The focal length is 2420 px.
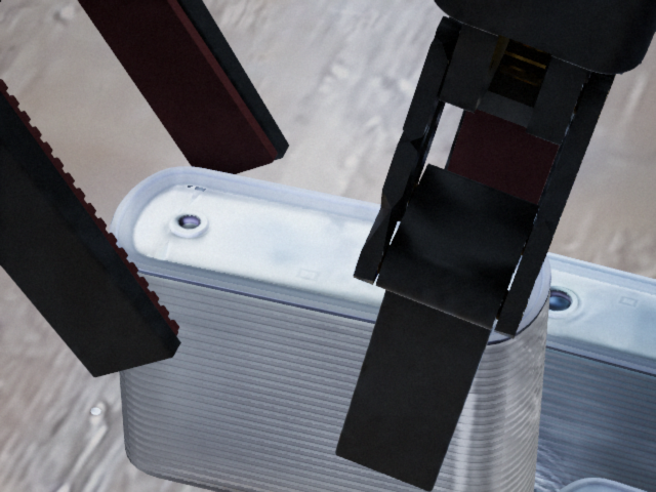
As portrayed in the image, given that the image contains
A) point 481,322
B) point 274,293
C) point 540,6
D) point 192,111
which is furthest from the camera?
point 192,111

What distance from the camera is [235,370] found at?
1.762 feet

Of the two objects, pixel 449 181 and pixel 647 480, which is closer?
pixel 449 181

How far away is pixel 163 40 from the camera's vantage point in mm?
545

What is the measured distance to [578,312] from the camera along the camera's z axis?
0.670 metres

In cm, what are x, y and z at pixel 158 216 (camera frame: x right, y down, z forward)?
(-3.8, -0.7, 54.2)

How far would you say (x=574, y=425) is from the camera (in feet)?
2.207

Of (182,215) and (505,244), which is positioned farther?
(182,215)

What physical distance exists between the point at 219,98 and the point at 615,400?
0.555 ft

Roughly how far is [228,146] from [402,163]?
0.118 m

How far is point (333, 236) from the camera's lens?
21.13 inches

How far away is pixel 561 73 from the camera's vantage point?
0.427 metres

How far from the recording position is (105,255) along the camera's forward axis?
49.8 cm

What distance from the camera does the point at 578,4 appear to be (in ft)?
1.356

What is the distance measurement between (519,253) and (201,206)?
104mm

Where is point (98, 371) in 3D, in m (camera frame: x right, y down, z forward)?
(-0.049, 0.027, 0.519)

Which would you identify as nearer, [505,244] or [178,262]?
[505,244]

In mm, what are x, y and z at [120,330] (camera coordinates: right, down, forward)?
(-44, 18, 508)

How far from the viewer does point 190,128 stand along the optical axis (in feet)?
1.836

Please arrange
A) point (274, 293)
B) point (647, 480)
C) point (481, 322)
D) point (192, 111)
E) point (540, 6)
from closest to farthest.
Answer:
1. point (540, 6)
2. point (481, 322)
3. point (274, 293)
4. point (192, 111)
5. point (647, 480)

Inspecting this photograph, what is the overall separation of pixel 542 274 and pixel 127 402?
0.103m

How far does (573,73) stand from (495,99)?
33mm

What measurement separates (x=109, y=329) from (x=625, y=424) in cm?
20.4
